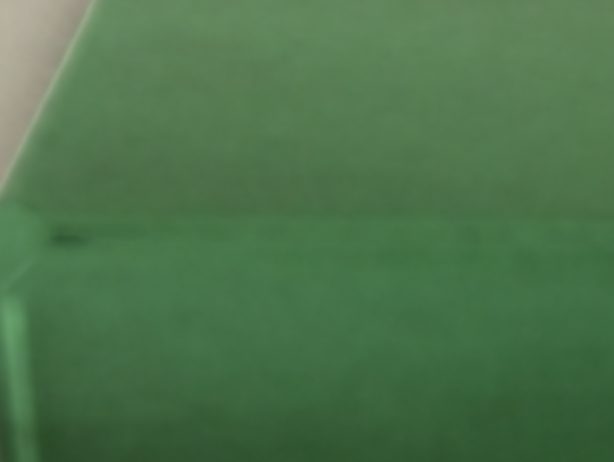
camera depth of pixel [466, 189]: 6.8 centimetres.
pixel [201, 286] depth estimate: 6.4 centimetres.
pixel [424, 324] depth: 6.6 centimetres.
pixel [567, 127] depth value: 7.5 centimetres.
estimated depth of pixel [98, 415]: 6.8 centimetres.
pixel [353, 94] z-depth: 8.0 centimetres.
